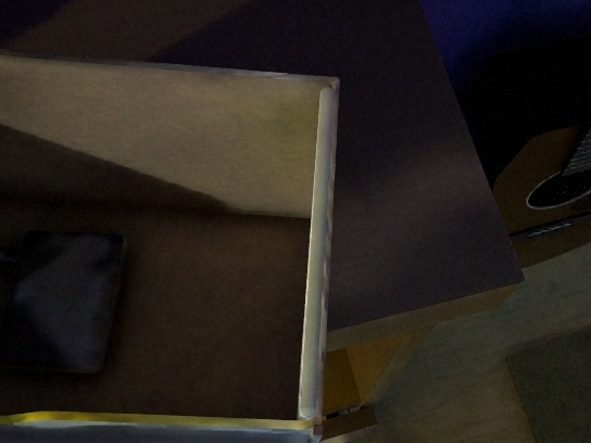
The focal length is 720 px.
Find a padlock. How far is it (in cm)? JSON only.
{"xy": [74, 266], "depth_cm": 22.0}
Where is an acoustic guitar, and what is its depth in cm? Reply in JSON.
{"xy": [557, 182], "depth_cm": 123.9}
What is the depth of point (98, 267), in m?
0.220
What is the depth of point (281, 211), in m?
0.238
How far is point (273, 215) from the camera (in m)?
0.242
